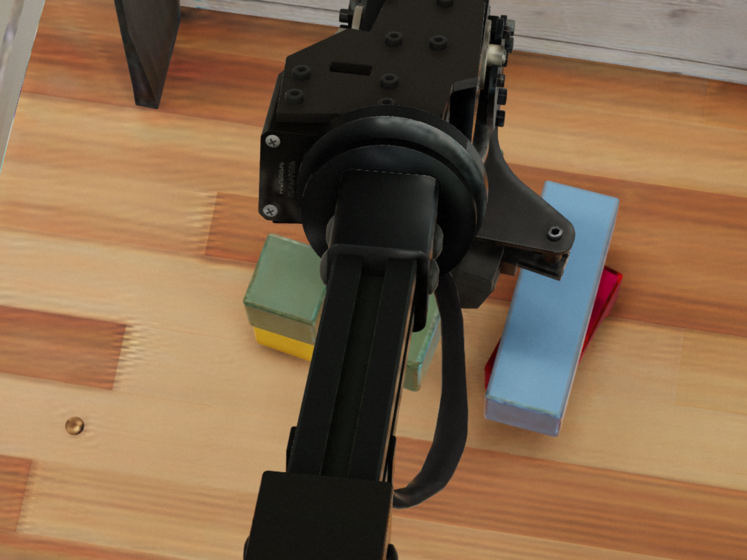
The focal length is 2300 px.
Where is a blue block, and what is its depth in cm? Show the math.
Pixel: (542, 327)
Edge pixels: (512, 298), (590, 318)
Size in the image = √((590 - 512)² + (318 - 298)²) = 81 px
Physical size ≈ 3.0 cm
Depth = focal length × physical size / size in the image = 2300 × 3.0 / 81 = 85.2 cm
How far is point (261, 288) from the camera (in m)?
0.860
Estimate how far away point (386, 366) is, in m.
0.523
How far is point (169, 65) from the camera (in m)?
0.955
